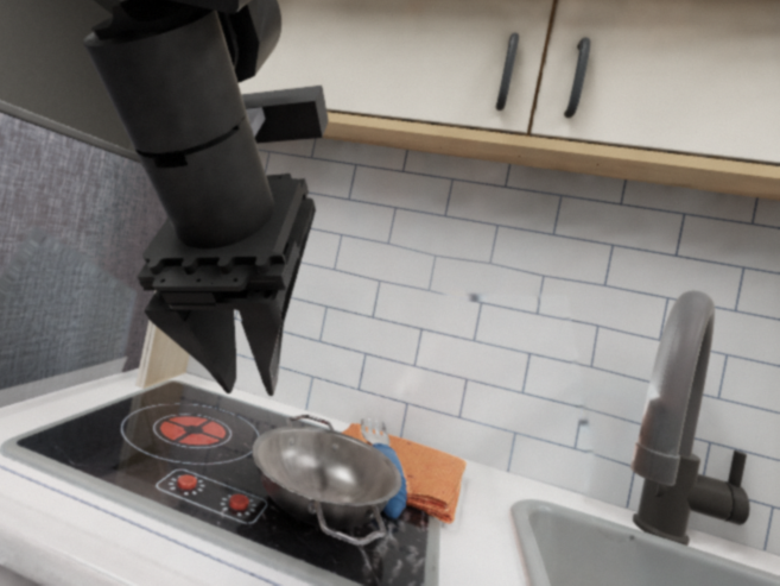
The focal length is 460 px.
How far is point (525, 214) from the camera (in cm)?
43.4
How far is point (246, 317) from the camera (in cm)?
23.4
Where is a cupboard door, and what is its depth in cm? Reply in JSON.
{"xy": [607, 94], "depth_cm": 36.5}
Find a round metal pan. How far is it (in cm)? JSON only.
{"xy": [290, 467], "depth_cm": 32.4}
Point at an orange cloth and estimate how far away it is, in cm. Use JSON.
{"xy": [420, 464], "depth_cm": 37.1}
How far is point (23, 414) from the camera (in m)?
0.346
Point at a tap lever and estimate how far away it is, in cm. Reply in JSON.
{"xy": [737, 514], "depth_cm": 34.4}
